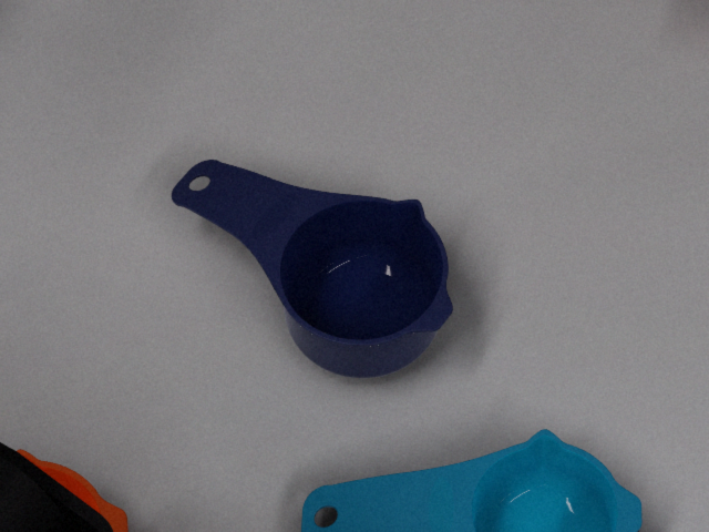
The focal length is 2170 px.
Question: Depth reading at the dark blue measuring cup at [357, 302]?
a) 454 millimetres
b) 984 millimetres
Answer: b

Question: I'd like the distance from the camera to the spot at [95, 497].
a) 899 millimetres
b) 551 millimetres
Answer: a

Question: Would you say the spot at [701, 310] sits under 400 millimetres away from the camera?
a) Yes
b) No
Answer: b

